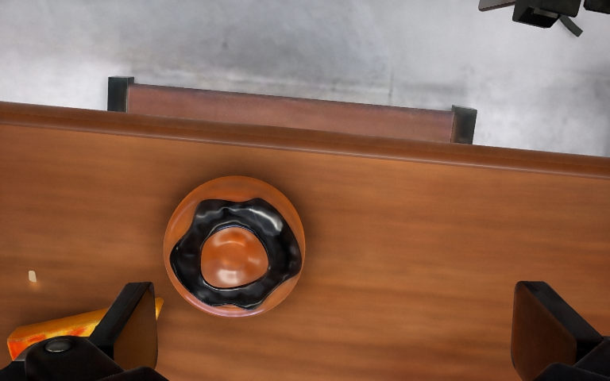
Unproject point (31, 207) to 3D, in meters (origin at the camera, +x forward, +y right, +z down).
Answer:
(0.307, -0.121, 0.008)

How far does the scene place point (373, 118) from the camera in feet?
3.284

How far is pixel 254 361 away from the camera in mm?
326

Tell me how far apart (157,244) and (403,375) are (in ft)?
0.429

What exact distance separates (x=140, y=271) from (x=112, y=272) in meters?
0.013

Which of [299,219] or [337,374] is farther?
[337,374]

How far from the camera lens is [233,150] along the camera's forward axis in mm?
301

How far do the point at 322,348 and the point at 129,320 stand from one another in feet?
0.642

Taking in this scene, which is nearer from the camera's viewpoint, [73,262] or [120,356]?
[120,356]

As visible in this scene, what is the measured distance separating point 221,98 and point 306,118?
0.126 meters

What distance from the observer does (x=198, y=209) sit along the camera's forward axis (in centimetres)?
28.1

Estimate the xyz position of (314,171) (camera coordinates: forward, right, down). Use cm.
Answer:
(30.4, 0.4, -0.9)

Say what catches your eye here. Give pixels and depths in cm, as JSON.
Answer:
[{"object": "doughnut toy", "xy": [225, 265], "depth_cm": 29.0}]

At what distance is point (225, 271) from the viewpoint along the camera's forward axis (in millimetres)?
290

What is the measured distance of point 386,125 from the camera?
100.3 cm

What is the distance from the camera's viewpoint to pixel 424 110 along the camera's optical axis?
0.999m

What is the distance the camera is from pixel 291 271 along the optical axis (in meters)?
0.287
